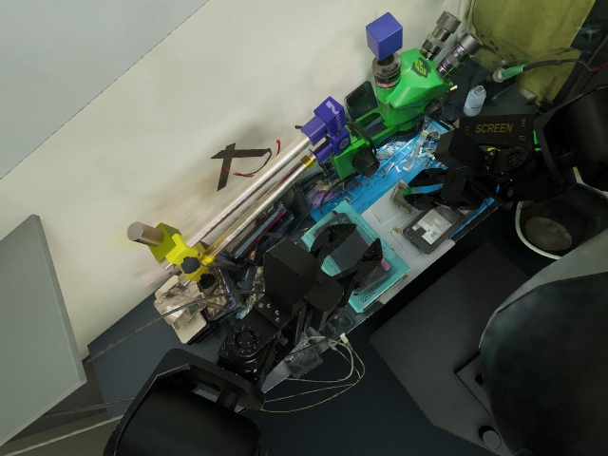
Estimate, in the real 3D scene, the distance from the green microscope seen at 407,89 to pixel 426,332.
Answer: roughly 86.4 cm
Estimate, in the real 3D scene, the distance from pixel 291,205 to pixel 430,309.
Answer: roughly 67.4 cm
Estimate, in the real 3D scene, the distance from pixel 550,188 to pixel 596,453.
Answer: roughly 41.1 cm
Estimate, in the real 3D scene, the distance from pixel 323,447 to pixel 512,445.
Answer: roughly 138.7 cm
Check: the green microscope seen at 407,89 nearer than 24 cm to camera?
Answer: no
